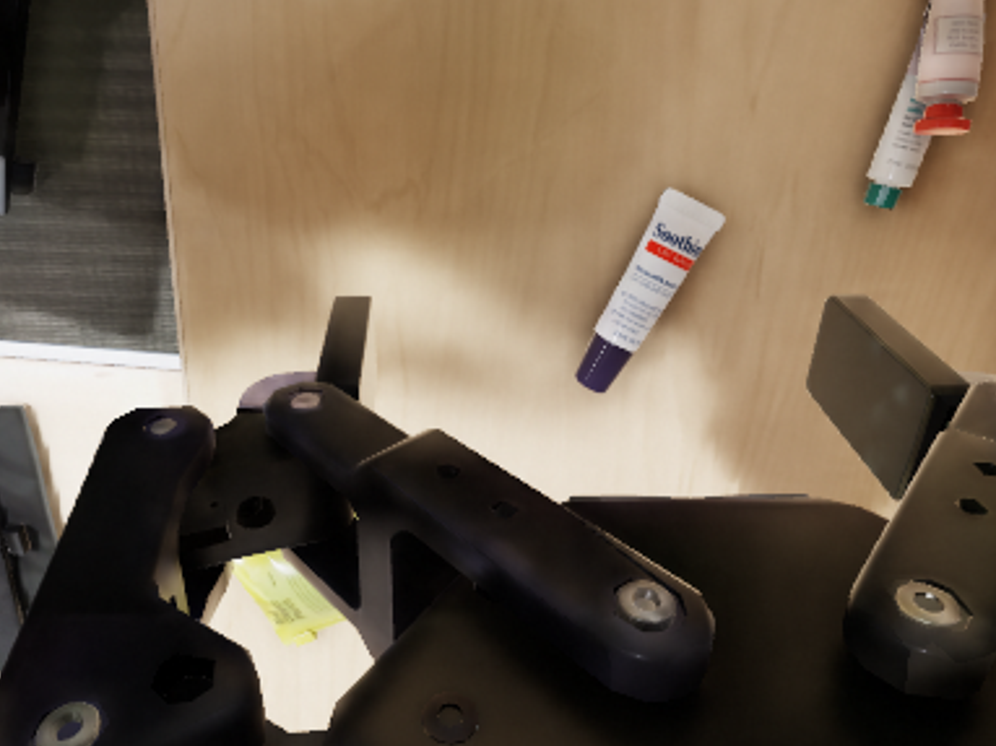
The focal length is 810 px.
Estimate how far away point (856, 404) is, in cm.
14.3
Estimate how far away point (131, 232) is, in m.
1.127
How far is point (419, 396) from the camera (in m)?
0.356
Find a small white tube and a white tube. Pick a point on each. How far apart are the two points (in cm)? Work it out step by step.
Small white tube: pixel (895, 170), depth ≈ 29.5 cm
White tube: pixel (693, 219), depth ≈ 31.6 cm
Offset across the image ≈ 6.8 cm
Depth offset = 31.6 - 29.5 = 2.1 cm
Total distance = sqrt(offset across the image^2 + depth offset^2) = sqrt(6.8^2 + 2.1^2) = 7.1 cm
